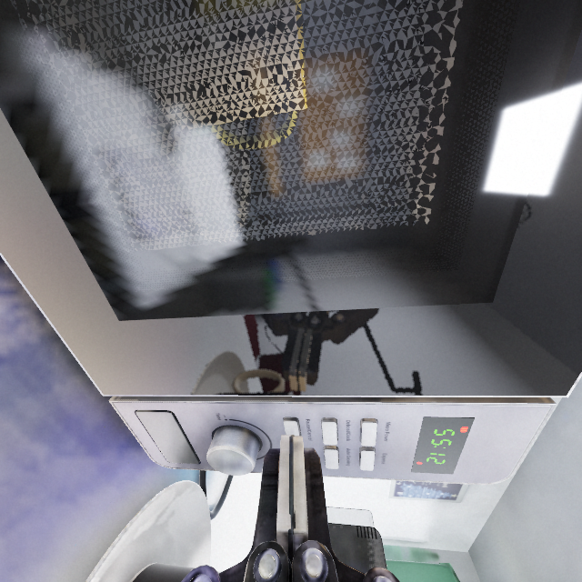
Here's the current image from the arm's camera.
Operator: Is distance camera to the point at 285,471 smaller than 4 centimetres?
A. Yes
B. No
Robot: B. No
Operator: How far does the camera sit from the point at 128,336?
A. 2.7 centimetres
B. 11.2 centimetres
C. 5.5 centimetres
D. 1.4 centimetres
Robot: B. 11.2 centimetres
Operator: Estimate how far from the lens the point at 568,124 is.
A. 3.0 centimetres
B. 6.0 centimetres
Robot: B. 6.0 centimetres
Operator: How much distance lies between the point at 110,514 and the point at 275,499, point to point?
A. 15.4 centimetres
B. 9.0 centimetres
Robot: A. 15.4 centimetres
